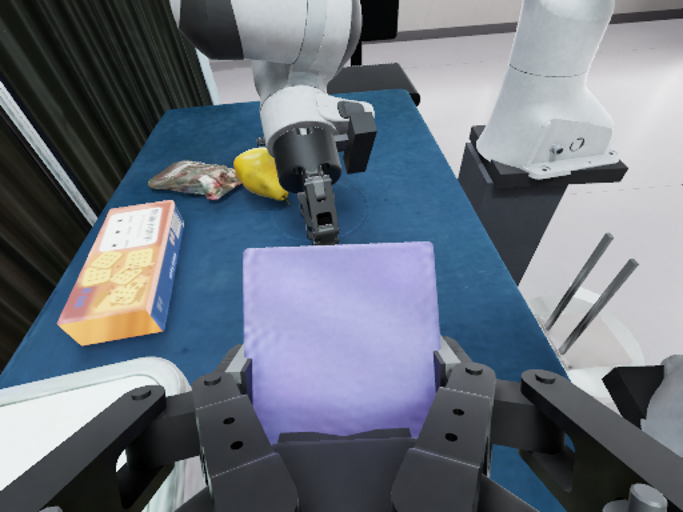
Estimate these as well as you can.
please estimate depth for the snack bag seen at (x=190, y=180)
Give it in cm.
60.4 cm
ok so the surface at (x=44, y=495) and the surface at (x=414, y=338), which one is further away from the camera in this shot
the surface at (x=414, y=338)
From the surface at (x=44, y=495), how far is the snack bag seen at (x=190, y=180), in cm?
60.2 cm
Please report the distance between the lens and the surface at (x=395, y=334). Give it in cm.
12.3 cm
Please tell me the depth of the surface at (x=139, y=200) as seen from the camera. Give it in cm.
60.3 cm
